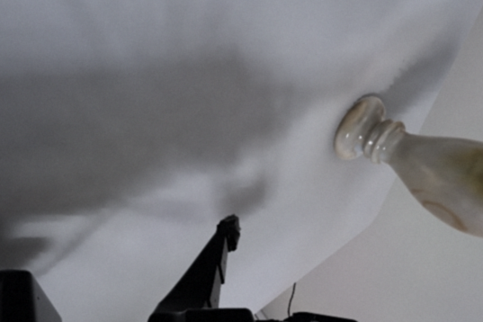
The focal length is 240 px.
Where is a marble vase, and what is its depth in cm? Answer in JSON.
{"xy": [458, 166], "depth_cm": 18.5}
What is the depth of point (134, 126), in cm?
13.4
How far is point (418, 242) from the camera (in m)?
0.817
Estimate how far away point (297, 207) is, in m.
0.307
